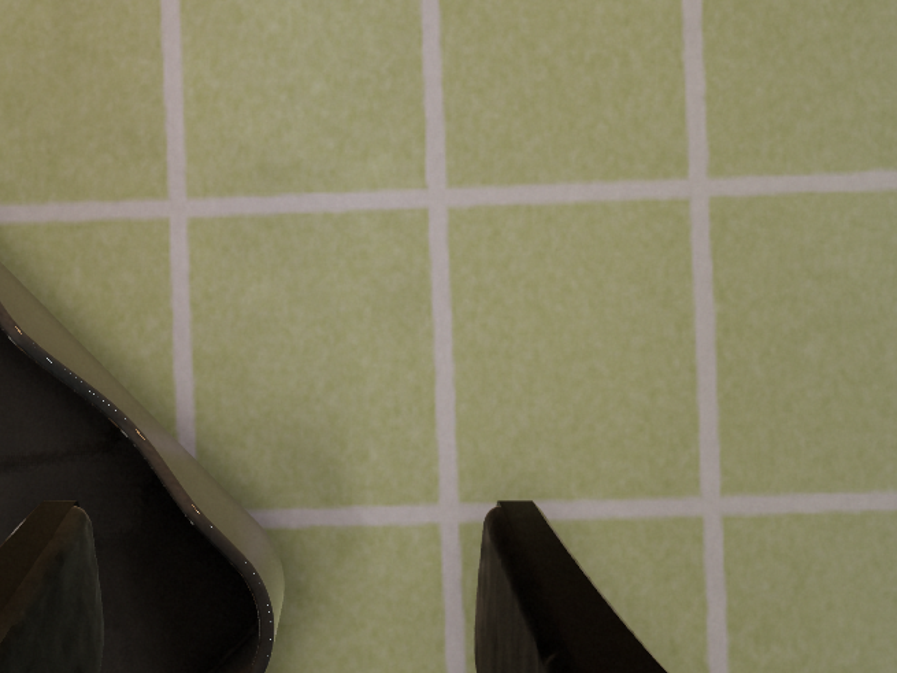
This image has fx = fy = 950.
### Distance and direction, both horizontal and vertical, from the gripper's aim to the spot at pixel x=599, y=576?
right by 45 millimetres, down by 19 millimetres

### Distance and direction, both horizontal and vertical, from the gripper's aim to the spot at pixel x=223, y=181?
left by 11 millimetres, up by 33 millimetres

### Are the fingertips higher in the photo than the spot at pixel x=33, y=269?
no

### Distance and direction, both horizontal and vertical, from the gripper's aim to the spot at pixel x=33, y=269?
left by 41 millimetres, up by 21 millimetres

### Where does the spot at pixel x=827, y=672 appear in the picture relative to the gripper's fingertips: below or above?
below

